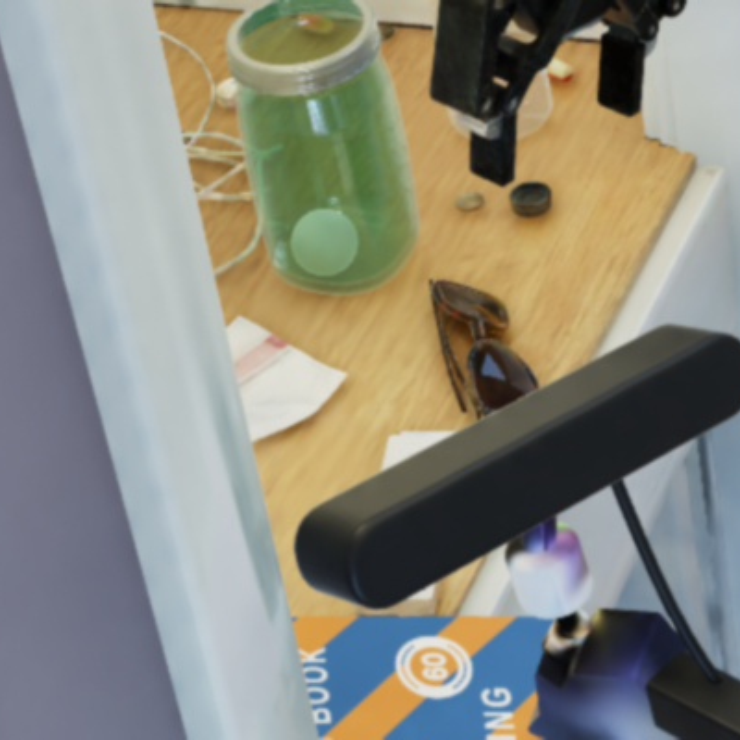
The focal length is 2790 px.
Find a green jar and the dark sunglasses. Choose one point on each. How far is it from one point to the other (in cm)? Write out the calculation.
Green jar: pixel (309, 119), depth ≈ 157.8 cm
Dark sunglasses: pixel (489, 378), depth ≈ 156.3 cm
Gap across the image ≈ 17.8 cm
Depth gap = 157.8 − 156.3 = 1.5 cm
Total distance = √(gap across the image² + depth gap²) = √(17.8² + 1.5²) = 17.9 cm
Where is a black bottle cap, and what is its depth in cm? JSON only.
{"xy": [524, 195], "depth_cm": 170.7}
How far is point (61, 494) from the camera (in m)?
0.81
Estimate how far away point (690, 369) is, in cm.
91.8
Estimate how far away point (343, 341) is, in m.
1.64
